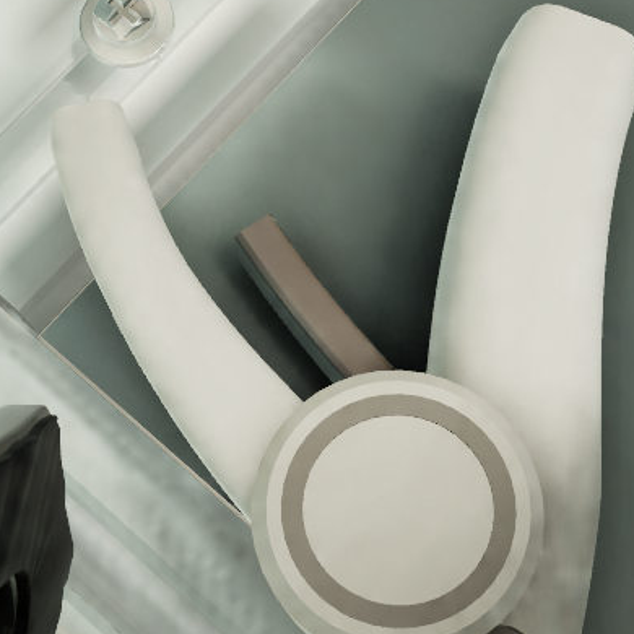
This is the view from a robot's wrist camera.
Has the off-white v-shaped gadget at (364, 488) got more than 20 cm of space between it and the camera? Yes or no?
=> No
Has the spot at (72, 122) got more than 30 cm of space between it and the camera? Yes or no?
=> No
Has the spot at (527, 438) got more than 5.4 cm of space between it and the camera? Yes or no?
=> Yes
Has the spot at (475, 85) got more than 9 cm of space between it and the camera? Yes or no?
=> Yes
